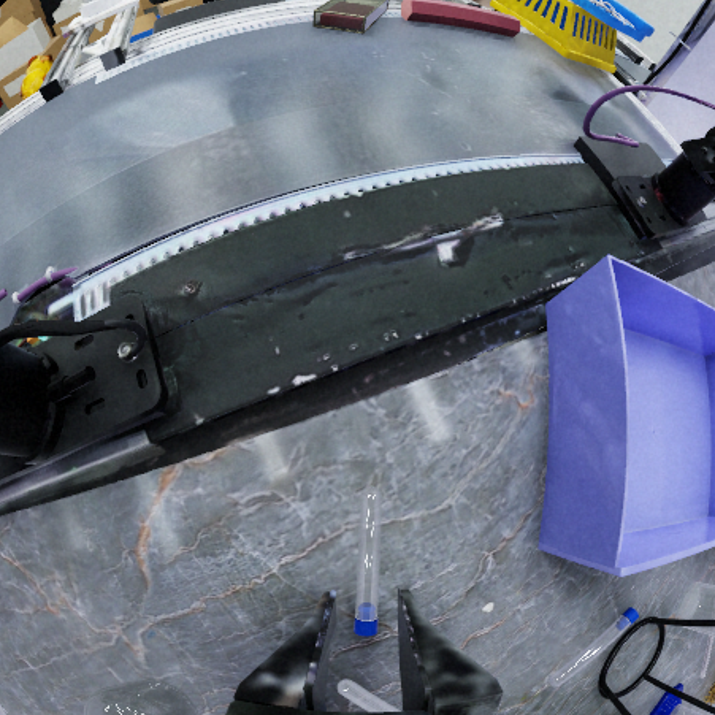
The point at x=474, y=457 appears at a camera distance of 192mm.
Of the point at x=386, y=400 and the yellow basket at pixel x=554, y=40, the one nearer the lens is the point at x=386, y=400.
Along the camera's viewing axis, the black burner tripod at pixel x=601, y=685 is 141mm out.
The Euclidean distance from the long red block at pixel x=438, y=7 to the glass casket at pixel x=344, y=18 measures 156mm.
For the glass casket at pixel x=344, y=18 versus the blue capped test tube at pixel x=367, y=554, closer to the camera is the blue capped test tube.
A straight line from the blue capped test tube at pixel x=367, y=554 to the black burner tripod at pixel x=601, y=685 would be 245mm long.
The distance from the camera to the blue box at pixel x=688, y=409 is 216mm.
